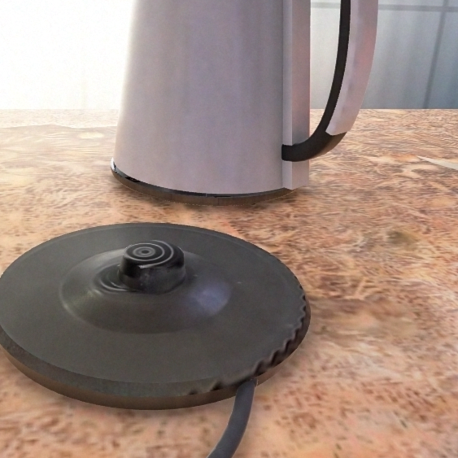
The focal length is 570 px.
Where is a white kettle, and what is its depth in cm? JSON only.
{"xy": [228, 40], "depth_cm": 38.0}
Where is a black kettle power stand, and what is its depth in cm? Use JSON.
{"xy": [130, 288], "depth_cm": 27.2}
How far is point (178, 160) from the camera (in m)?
0.406
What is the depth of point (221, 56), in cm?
38.3
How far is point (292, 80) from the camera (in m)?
0.396
